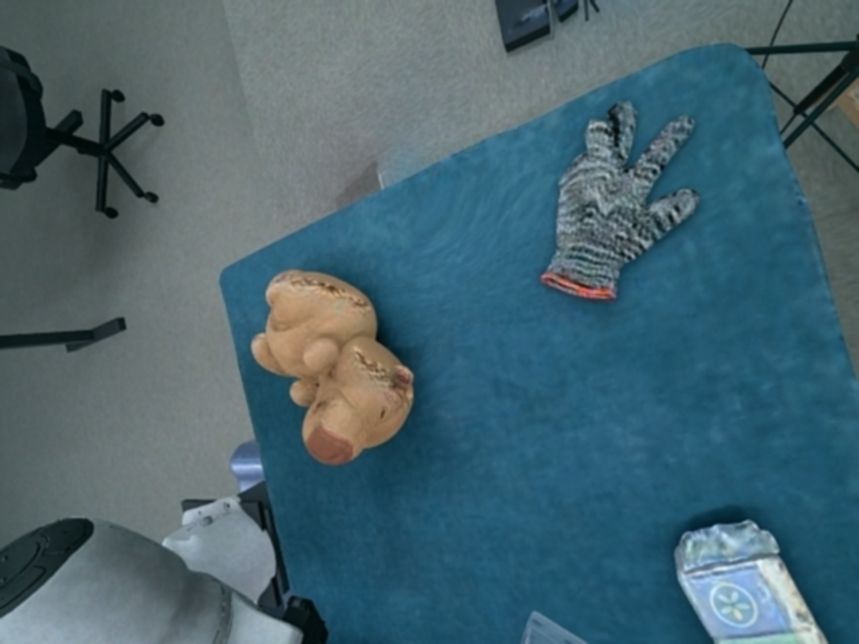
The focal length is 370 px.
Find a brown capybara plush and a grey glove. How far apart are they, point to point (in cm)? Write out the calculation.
Brown capybara plush: pixel (332, 349), depth ≈ 39.8 cm
Grey glove: pixel (603, 238), depth ≈ 37.3 cm
Offset across the image ≈ 30.0 cm
Depth offset = 39.8 - 37.3 = 2.5 cm
Distance = sqrt(offset across the image^2 + depth offset^2) = sqrt(30.0^2 + 2.5^2) = 30.1 cm
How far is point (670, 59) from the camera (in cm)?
35.0
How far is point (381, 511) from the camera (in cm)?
51.4
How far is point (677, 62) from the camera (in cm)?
34.8
